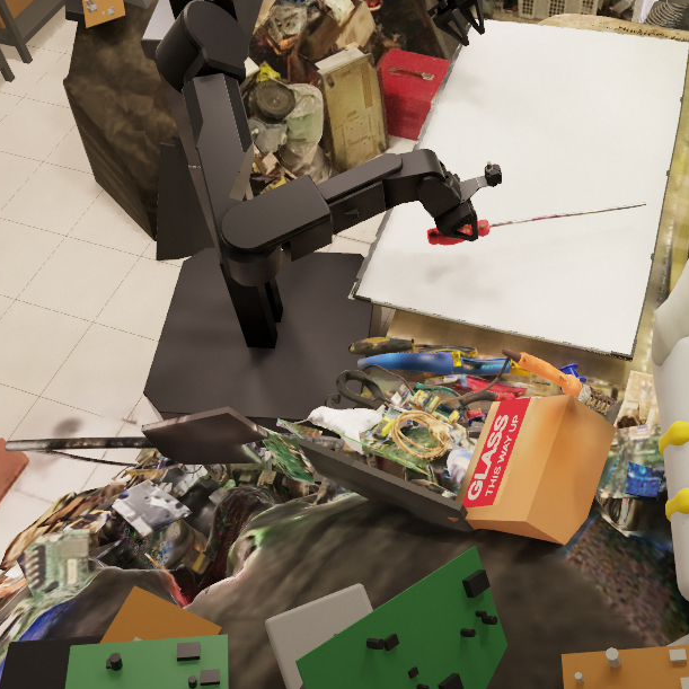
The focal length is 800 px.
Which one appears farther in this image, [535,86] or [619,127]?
[535,86]

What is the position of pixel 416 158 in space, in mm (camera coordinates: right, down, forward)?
(119, -302, 1333)

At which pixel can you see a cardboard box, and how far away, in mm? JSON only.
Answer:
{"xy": [536, 477], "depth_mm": 934}

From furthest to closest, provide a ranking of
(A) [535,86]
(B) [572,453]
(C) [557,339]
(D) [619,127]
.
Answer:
(A) [535,86]
(D) [619,127]
(C) [557,339]
(B) [572,453]

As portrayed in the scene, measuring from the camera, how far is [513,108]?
1.771m

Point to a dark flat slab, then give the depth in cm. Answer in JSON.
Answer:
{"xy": [227, 430], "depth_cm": 119.5}

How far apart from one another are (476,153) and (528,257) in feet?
1.005

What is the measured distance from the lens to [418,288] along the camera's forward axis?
1.489 meters

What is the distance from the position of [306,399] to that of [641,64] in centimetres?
116.0

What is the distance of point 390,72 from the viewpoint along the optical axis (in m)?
3.107

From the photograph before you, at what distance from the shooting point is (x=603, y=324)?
1.400m

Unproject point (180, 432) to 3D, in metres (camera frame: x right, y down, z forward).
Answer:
(-0.243, 0.132, 1.211)

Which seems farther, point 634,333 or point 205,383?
point 205,383

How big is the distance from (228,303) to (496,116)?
1.017 meters

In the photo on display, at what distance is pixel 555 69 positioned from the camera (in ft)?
6.033

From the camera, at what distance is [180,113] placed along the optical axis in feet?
5.545

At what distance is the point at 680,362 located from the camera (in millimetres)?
895

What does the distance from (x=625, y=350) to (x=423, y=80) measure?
6.461 feet

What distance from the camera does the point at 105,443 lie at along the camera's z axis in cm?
144.1
